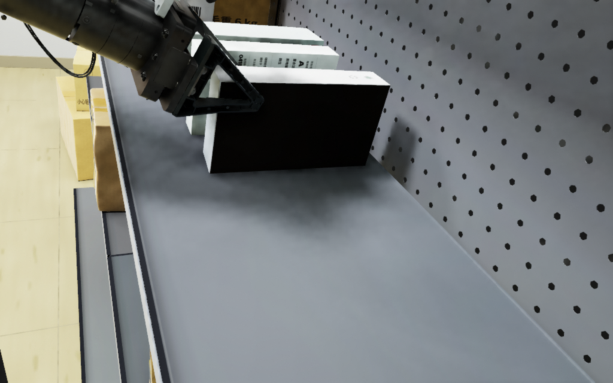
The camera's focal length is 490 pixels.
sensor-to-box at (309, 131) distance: 48.7 cm
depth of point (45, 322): 158.2 cm
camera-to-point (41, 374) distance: 142.9 cm
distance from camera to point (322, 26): 70.7 cm
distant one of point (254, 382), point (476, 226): Point (476, 226)
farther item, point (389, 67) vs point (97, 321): Point (97, 321)
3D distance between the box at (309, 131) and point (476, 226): 18.4 cm
